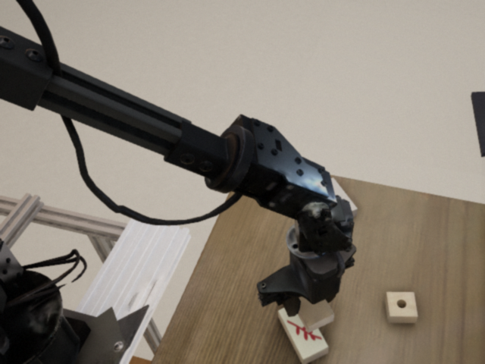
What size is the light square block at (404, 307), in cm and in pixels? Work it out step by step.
True size ~ 3.2 cm
Opposite edges: (385, 307), (416, 307)
Size in pixels = 416 - 385 = 31 px
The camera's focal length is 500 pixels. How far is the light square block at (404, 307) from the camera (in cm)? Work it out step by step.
Depth = focal length * true size / size in pixels = 500 * 3.2 / 31 = 51.6 cm
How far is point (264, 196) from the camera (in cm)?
36.3
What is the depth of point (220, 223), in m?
0.626
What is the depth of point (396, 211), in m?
0.632
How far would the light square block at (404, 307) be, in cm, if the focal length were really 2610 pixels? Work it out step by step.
Depth = focal length * true size / size in pixels = 2610 * 3.2 / 31 = 269.4 cm
